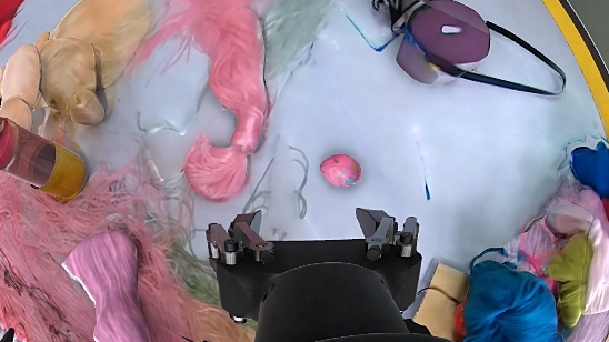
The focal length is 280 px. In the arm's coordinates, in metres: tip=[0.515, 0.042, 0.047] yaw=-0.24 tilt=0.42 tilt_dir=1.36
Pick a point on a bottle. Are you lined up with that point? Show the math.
Bottle: at (32, 151)
Going straight down, the gripper lands at: (306, 224)
Gap right in the picture ≈ -0.350 m
Gap up in the picture ≈ 0.060 m
Picture right, in the arm's axes = (cos(yaw), sin(yaw)) = (cos(-0.24), sin(-0.24)) = (0.971, -0.238)
Picture up, in the arm's axes = (-sin(yaw), cos(yaw)) = (0.238, 0.971)
Move = gap right · picture right + gap up · picture up = -0.350 · (0.971, -0.238) + 0.060 · (0.238, 0.971) = (-0.326, 0.142) m
New position = tip + move = (0.515, 0.042) + (-0.326, 0.142) = (0.189, 0.184) m
Length of the move = √((-0.326)² + 0.142²) = 0.356 m
Lined up (within 0.02 m)? 0.356 ≥ 0.02, so no
